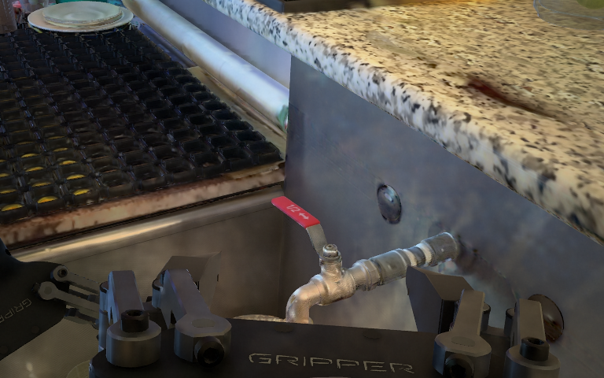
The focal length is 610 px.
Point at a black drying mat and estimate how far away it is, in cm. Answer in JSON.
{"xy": [50, 115], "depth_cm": 89.1}
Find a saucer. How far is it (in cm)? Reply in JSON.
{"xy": [94, 16], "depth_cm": 129.9}
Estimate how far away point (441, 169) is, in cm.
55.9
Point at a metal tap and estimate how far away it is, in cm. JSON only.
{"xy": [362, 272], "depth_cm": 51.3}
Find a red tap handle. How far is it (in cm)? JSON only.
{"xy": [316, 240], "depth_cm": 50.5}
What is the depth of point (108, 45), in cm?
118.0
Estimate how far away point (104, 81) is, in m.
1.028
